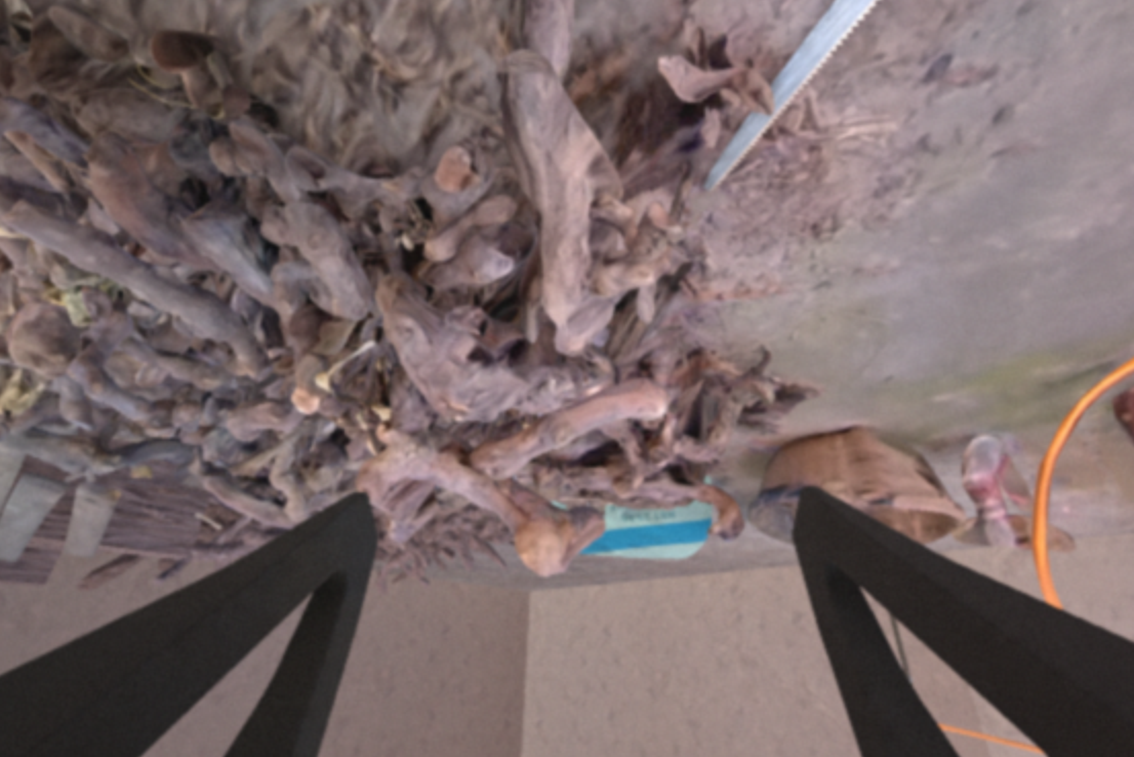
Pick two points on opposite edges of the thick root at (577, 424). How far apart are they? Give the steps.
Actual size ≈ 22.5 cm
Edges: (469, 467), (666, 389)
Size in the image = √((666 − 469)² + (467 − 389)²) = 212 px
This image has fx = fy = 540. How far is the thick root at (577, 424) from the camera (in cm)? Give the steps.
Depth = focal length × actual size / size in the image = 540 × 22.5 / 212 = 57.3 cm
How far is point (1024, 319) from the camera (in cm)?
95.4
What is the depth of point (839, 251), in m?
0.815
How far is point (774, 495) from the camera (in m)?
1.319
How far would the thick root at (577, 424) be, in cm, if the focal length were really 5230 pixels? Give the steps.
Depth = focal length × actual size / size in the image = 5230 × 22.5 / 212 = 555.1 cm
